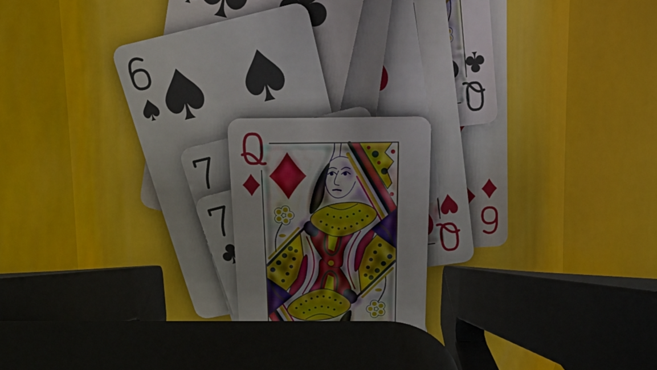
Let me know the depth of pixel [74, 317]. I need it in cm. 8.2 cm
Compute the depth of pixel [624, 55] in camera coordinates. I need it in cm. 12.3 cm
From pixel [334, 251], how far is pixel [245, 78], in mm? 54 mm
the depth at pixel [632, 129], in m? 0.121 m
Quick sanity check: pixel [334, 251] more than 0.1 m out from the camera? Yes
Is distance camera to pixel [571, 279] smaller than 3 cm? No
